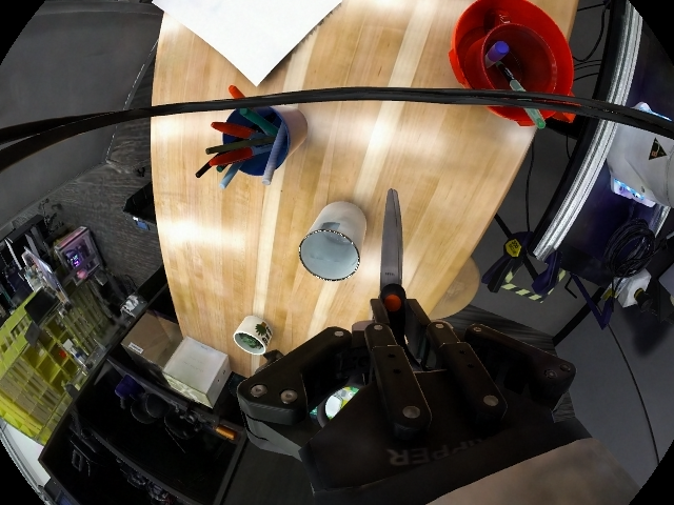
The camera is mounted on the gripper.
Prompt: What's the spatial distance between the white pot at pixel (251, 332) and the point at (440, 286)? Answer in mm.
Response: Approximately 389 mm

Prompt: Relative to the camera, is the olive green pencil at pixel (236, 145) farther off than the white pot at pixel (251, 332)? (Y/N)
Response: N

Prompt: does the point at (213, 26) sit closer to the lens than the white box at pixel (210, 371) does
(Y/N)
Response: Y

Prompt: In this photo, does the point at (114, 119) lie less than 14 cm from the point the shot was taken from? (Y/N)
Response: Y

